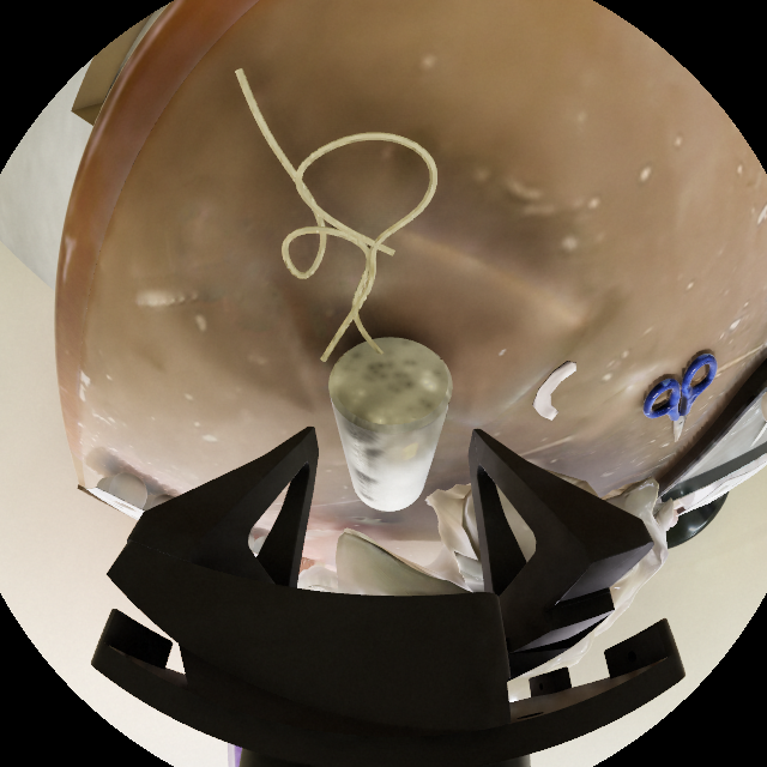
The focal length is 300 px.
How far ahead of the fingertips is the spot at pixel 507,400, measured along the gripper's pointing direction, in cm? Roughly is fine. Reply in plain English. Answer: 1cm more.
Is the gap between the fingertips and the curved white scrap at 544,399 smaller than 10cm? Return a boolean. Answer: True
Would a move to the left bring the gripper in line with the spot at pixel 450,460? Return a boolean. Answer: False
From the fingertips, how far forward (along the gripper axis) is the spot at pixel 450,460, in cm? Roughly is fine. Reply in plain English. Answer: 3cm forward.
